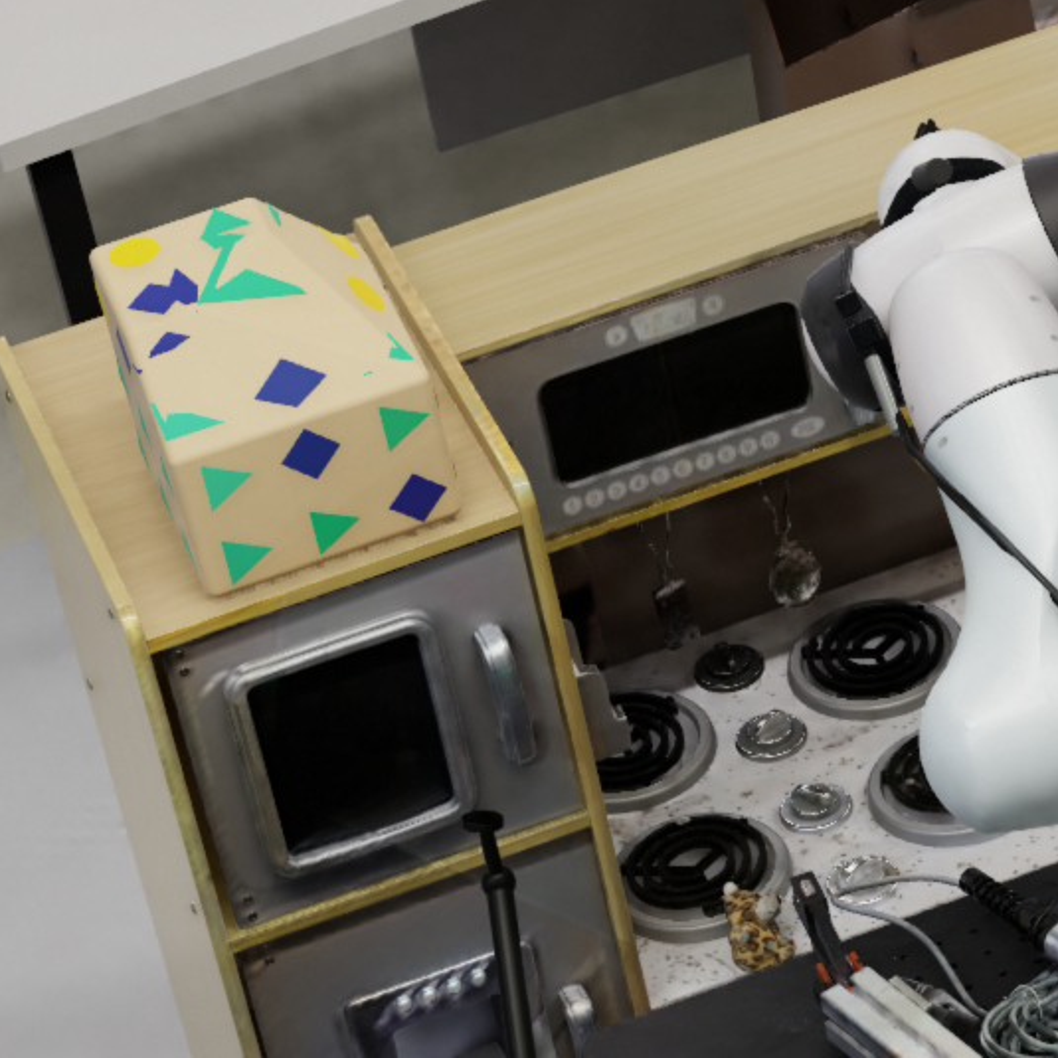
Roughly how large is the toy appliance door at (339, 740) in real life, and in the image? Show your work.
Actual size ≈ 24.8 cm
Endpoints: (198, 790), (549, 668)
Size in pixels = sqrt((549 - 198)^2 + (790 - 668)^2) = 372 px
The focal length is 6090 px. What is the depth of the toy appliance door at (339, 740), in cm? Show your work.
Distance from the camera = focal length * actual size / size in pixels = 6090 * 24.8 / 372 = 406.0 cm
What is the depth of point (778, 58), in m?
5.738
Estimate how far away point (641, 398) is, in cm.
427.4
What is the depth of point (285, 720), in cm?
402.1
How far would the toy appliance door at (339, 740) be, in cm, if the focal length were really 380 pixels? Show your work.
Distance from the camera = focal length * actual size / size in pixels = 380 * 24.8 / 372 = 25.3 cm
